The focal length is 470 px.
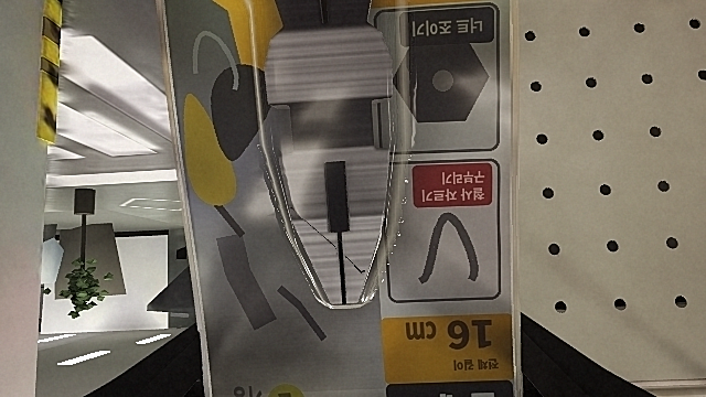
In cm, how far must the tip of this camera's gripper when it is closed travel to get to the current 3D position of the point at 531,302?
15.0

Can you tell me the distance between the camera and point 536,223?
242 millimetres

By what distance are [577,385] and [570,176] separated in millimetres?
190

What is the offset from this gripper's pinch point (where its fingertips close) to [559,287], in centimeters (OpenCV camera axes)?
(10.3, 1.2, 12.0)

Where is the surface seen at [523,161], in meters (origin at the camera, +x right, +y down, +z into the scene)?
(0.090, -0.019, 0.247)

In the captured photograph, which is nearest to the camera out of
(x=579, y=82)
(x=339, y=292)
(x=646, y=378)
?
(x=339, y=292)

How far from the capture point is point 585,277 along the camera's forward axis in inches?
9.31

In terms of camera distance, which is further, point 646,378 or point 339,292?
point 646,378

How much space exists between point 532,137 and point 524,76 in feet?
0.111

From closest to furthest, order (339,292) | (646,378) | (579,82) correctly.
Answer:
(339,292), (646,378), (579,82)

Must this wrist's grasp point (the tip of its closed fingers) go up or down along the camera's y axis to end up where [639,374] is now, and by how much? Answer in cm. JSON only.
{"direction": "down", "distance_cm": 5.2}

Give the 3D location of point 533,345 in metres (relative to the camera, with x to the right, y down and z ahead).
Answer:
(0.035, 0.029, 0.092)

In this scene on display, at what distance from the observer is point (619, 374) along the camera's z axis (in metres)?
0.229

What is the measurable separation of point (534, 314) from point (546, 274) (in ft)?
0.070

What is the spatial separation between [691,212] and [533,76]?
105 mm

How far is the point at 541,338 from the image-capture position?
93mm

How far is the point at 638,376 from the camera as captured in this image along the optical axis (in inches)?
8.99

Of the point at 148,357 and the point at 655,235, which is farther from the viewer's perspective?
the point at 655,235

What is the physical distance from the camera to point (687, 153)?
0.794ft

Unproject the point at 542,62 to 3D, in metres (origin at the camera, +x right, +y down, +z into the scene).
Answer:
(0.102, -0.074, 0.254)

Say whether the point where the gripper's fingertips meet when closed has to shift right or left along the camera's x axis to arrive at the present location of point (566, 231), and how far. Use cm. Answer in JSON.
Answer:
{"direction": "right", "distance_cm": 10.8}

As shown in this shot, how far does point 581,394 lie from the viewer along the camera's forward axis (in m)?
0.074

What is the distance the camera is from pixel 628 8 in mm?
255

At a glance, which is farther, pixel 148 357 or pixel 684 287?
pixel 684 287

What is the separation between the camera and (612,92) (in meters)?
0.249
